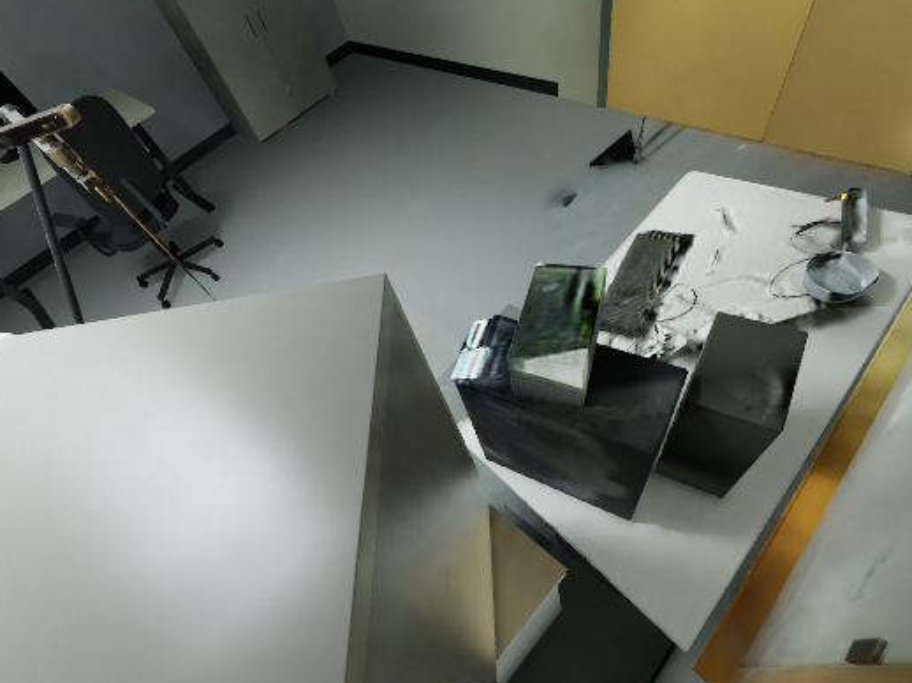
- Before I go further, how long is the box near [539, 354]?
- approx. 24.7 centimeters
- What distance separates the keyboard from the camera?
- approx. 145.6 centimeters
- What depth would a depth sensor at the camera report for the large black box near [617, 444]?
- approx. 78.0 centimeters
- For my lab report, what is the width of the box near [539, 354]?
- approx. 13.6 centimeters
